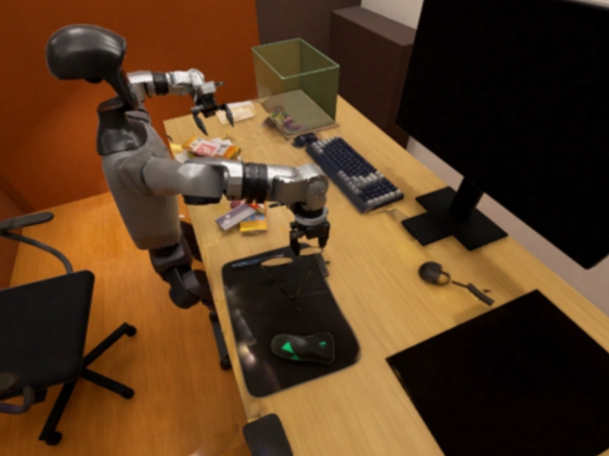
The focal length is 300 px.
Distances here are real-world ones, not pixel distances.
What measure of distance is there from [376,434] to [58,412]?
1327mm

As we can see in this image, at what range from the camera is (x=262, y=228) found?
34.00 inches

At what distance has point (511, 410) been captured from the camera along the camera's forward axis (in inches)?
22.37

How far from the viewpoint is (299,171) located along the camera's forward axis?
0.520 m

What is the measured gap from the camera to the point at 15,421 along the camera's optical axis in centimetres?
117.5

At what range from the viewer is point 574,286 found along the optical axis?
141.1cm

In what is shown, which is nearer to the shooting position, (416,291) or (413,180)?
(416,291)

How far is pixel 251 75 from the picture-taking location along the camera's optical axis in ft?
6.986

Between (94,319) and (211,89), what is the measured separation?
4.502 feet

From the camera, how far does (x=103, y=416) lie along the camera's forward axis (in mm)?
1197

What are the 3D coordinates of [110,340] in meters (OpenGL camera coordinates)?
(-0.912, -0.529, -1.330)

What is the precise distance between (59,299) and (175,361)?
568mm

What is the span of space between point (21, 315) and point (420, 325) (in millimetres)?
1312

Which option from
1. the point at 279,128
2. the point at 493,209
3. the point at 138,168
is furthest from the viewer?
the point at 493,209

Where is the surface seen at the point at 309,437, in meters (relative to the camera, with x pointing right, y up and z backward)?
(0.007, -0.383, -0.532)

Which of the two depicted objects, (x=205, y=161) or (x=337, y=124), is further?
(x=337, y=124)

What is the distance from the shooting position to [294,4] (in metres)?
1.973
